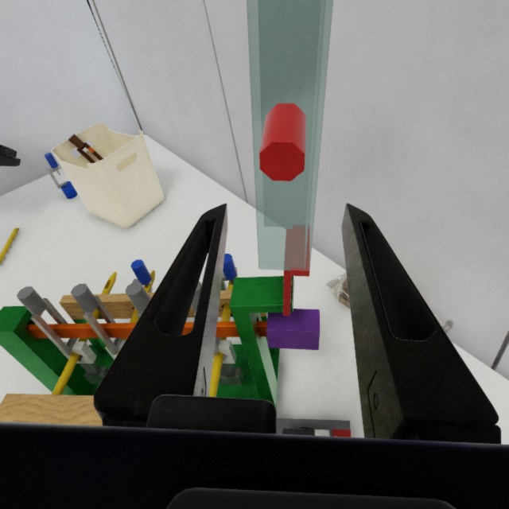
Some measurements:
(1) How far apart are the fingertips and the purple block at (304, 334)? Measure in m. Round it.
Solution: ~0.17 m.
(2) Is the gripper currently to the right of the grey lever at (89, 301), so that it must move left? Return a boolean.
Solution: True
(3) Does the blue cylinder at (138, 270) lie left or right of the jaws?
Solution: Left.
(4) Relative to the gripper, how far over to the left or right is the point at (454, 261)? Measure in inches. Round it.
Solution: 6 in to the right.
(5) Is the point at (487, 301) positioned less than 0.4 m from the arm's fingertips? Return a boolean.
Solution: True
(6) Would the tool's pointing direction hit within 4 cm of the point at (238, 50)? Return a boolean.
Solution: False
